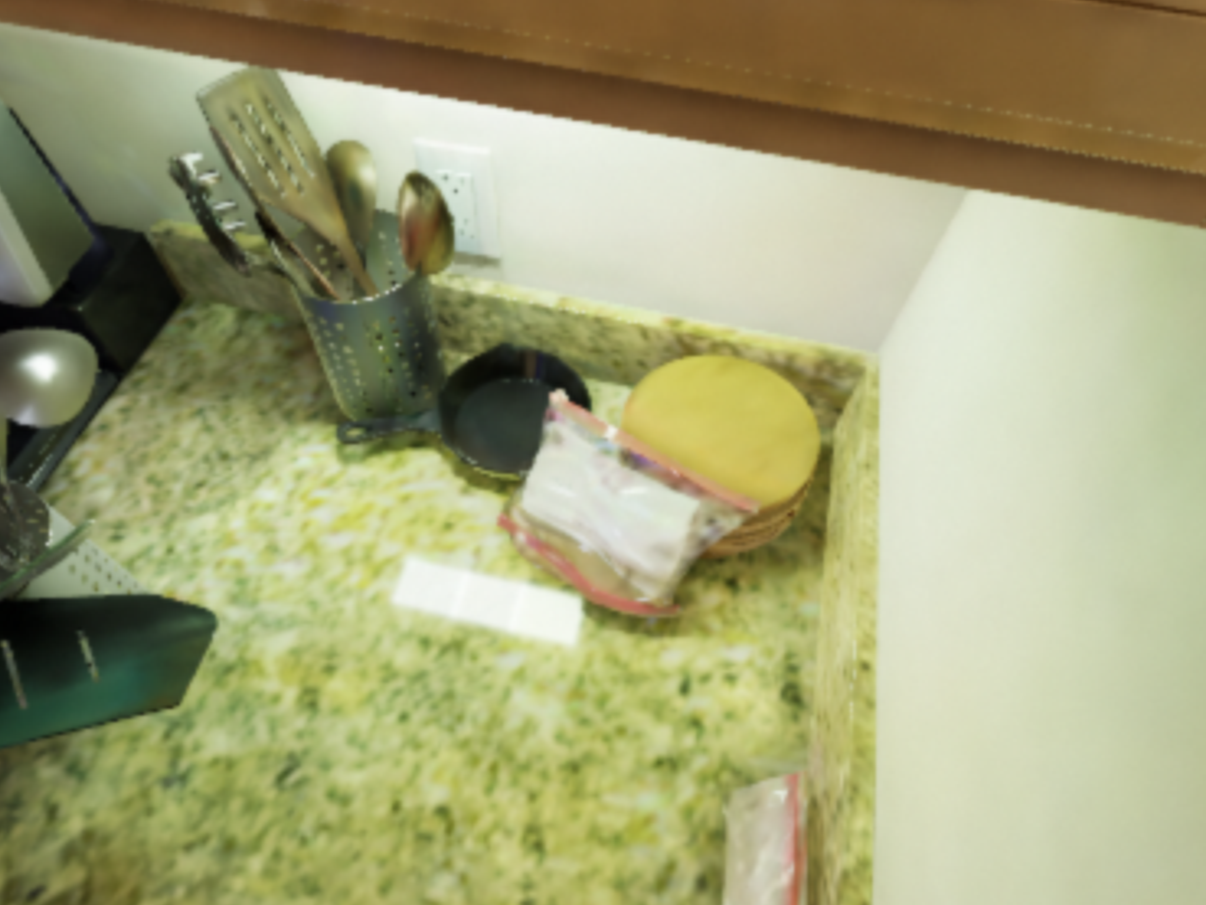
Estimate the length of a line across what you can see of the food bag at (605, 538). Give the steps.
Actual span ≈ 14.0 cm
Endpoints: (577, 590), (655, 450)
Apparent span = √((655 - 577)² + (590 - 450)²) = 160 px
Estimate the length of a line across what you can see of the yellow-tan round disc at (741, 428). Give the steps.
Actual span ≈ 17.4 cm
Endpoints: (653, 372), (810, 471)
Apparent span = √((810 - 653)² + (471 - 372)²) = 186 px
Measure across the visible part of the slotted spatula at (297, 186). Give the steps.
Actual span ≈ 6.0 cm
Endpoints: (268, 203), (326, 170)
Apparent span = √((326 - 268)² + (203 - 170)²) = 67 px
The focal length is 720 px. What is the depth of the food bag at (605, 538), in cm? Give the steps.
Distance = focal length × actual span / apparent span = 720 × 14.0 / 160 = 63.0 cm
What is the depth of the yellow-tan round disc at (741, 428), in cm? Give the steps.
Distance = focal length × actual span / apparent span = 720 × 17.4 / 186 = 67.4 cm
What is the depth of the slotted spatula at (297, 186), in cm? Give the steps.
Distance = focal length × actual span / apparent span = 720 × 6.0 / 67 = 64.5 cm
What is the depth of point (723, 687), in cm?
62.3
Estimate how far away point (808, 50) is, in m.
0.186
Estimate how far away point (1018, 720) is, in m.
0.339
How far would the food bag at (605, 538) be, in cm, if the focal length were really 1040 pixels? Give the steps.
Distance = focal length × actual span / apparent span = 1040 × 14.0 / 160 = 91.0 cm
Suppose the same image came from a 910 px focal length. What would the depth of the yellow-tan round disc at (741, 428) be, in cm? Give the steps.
Distance = focal length × actual span / apparent span = 910 × 17.4 / 186 = 85.1 cm
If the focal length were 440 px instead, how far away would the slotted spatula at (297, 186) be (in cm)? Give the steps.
Distance = focal length × actual span / apparent span = 440 × 6.0 / 67 = 39.4 cm
